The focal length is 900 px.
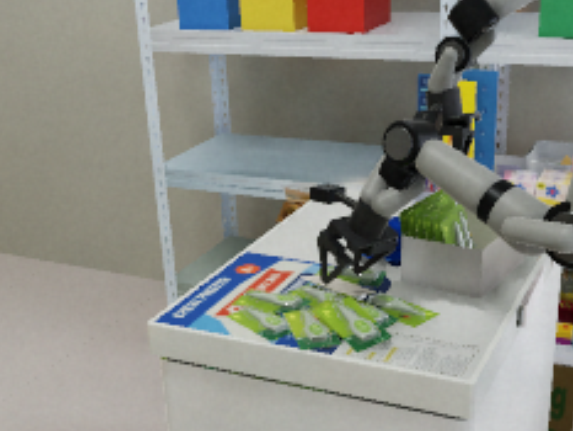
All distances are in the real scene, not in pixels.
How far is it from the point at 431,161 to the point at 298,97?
72.83 inches

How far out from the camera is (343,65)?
2.942 metres

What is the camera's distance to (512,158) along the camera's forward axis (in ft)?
8.731

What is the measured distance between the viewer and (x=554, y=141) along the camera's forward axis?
2.627 metres

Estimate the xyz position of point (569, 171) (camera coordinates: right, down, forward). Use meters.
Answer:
(0.730, -0.112, 2.337)

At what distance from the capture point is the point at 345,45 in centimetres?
236.2

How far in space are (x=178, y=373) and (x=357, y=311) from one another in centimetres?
29.7

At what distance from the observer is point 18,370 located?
2.948m

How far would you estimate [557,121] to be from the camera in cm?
269.1

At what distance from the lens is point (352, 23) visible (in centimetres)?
236.1

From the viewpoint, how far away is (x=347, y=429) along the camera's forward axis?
127.0cm

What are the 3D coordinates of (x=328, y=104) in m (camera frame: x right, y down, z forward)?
(0.138, -0.365, 3.011)
